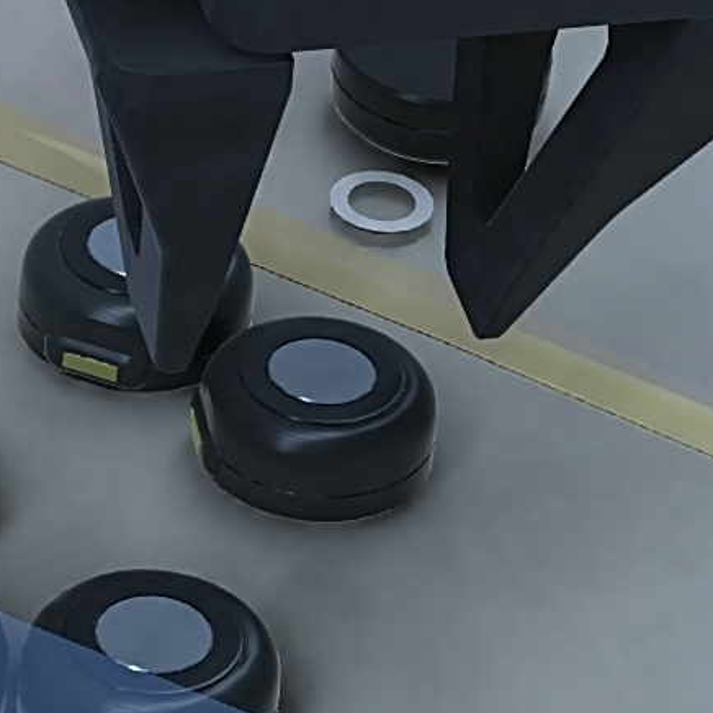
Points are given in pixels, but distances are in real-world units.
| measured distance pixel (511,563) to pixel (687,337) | 5.5 centimetres. |
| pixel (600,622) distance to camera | 56.7 centimetres. |
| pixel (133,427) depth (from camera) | 58.8 centimetres. |
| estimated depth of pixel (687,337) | 61.5 centimetres. |
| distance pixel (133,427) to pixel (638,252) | 8.0 centimetres. |
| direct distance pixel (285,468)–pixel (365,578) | 1.6 centimetres. |
